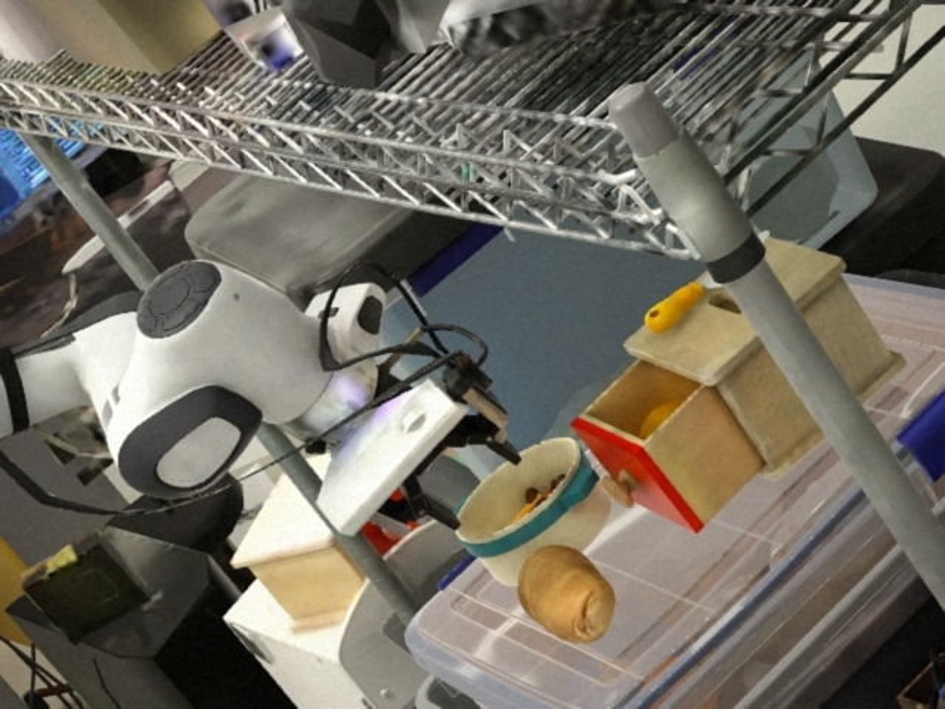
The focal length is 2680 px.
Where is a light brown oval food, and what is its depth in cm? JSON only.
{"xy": [586, 598], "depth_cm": 201.7}
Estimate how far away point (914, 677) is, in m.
2.049
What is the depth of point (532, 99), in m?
1.556
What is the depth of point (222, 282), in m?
1.933
